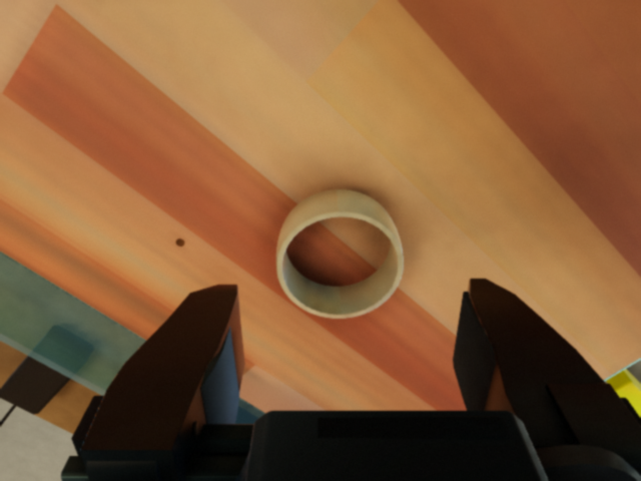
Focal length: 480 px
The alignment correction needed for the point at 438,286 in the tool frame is 3 cm right and 2 cm down.
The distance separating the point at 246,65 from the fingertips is 7 cm.
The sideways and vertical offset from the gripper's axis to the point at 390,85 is 1 cm right and 5 cm up.
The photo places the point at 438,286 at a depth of 17 cm.
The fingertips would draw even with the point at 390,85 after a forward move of 4 cm.
